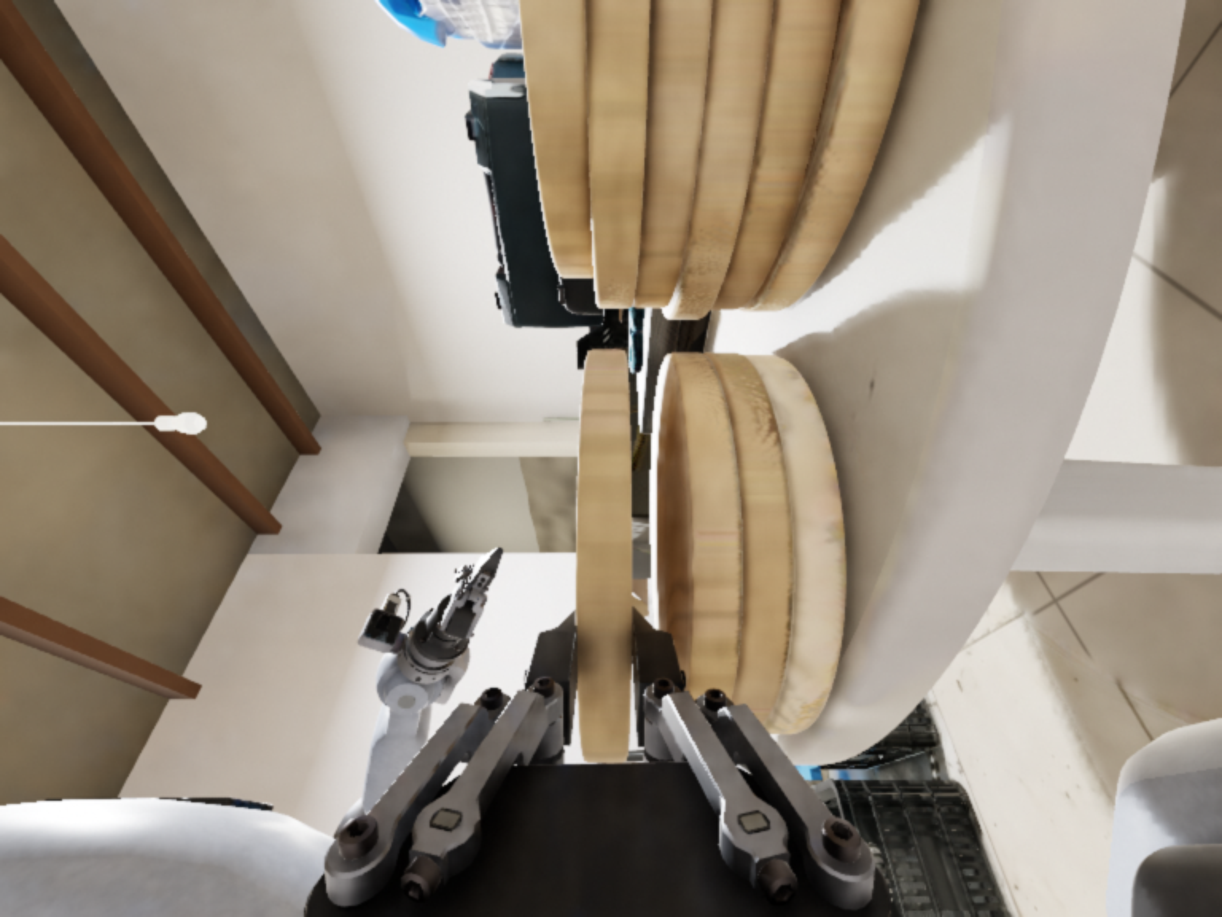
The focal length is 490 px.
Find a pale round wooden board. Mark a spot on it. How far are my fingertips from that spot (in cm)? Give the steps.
Where the fingertips would meet: pixel (606, 611), depth ≈ 19.5 cm
Pale round wooden board: pixel (828, 537), depth ≈ 18.4 cm
Ahead = object depth - fingertip depth = 18.4 - 19.5 = -1.1 cm
Right of the fingertips ≈ 8.4 cm
Down from the fingertips ≈ -3.1 cm
Distance = sqrt(ahead^2 + right^2 + down^2) = sqrt((-1.1)^2 + 8.4^2 + (-3.1)^2) = 9.0 cm
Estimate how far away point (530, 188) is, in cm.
64.7
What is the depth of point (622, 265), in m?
0.205
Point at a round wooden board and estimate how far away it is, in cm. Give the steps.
Location: (600, 586)
Opposite edges: (575, 556), (631, 556)
Apparent size = 631 - 575 = 56 px
Real size ≈ 1.9 cm
Distance = focal length * real size / apparent size = 490 * 1.9 / 56 = 16.6 cm
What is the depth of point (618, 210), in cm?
18.2
